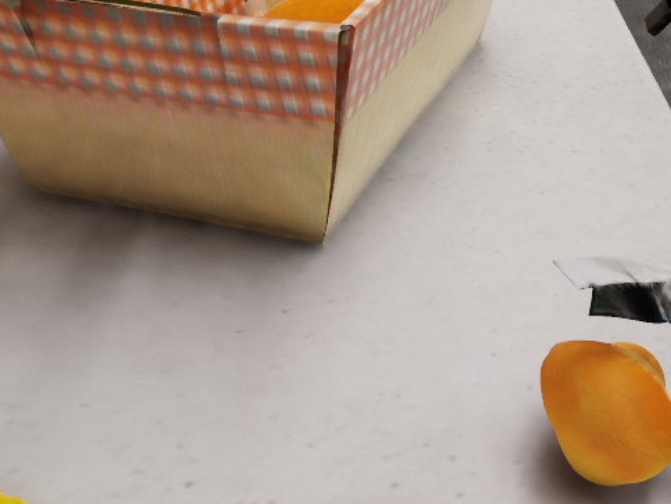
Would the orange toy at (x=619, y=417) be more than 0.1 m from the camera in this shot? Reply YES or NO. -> YES
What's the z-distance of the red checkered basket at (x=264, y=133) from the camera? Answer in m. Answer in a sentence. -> Looking through the camera, the red checkered basket at (x=264, y=133) is about 0.414 m away.
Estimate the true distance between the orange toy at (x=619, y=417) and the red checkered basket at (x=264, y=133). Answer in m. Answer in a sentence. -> The straight-line distance between the orange toy at (x=619, y=417) and the red checkered basket at (x=264, y=133) is 0.174 m.
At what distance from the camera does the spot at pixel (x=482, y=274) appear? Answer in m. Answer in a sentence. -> In camera coordinates, the spot at pixel (x=482, y=274) has a depth of 0.423 m.
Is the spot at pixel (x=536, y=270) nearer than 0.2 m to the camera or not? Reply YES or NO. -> NO
